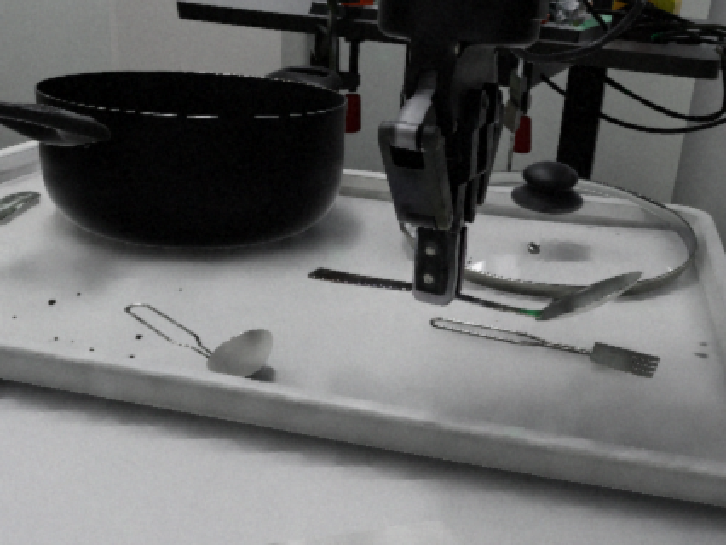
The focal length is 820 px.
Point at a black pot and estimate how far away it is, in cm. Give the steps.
Location: (103, 157)
Endpoints: (40, 163), (344, 154)
Apparent size = √((344 - 40)² + (163 - 154)²) = 304 px
Actual size ≈ 22.4 cm
Distance = focal length · actual size / apparent size = 820 · 22.4 / 304 = 60.4 cm
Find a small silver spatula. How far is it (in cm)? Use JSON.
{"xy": [617, 355], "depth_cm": 49.3}
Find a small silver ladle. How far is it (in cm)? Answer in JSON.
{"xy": [237, 349], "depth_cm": 42.2}
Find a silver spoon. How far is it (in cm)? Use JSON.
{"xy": [568, 305], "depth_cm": 40.5}
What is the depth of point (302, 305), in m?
0.538
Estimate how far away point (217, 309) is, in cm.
52.2
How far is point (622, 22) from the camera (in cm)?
48.6
